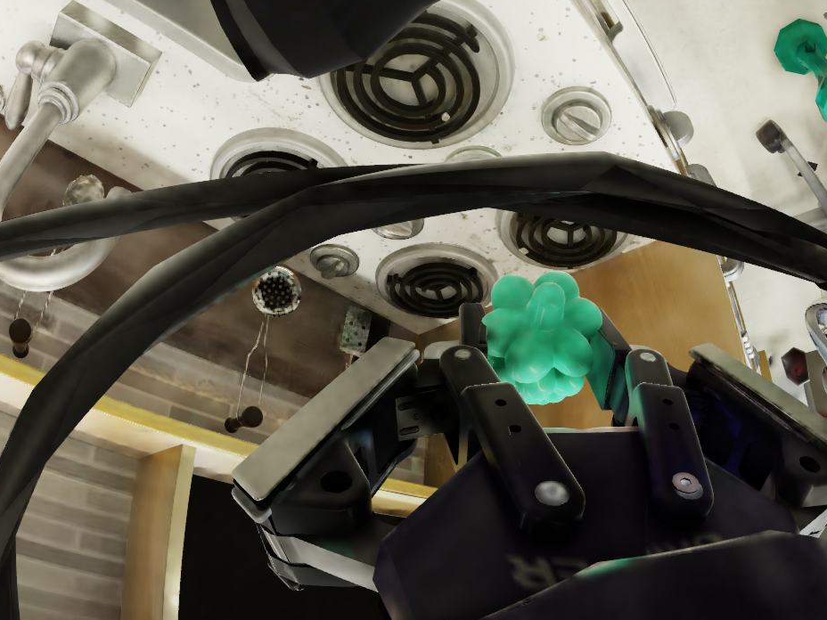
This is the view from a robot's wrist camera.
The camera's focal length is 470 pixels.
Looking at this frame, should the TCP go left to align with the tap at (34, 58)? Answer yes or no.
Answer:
yes
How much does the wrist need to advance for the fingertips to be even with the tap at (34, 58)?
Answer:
approximately 10 cm
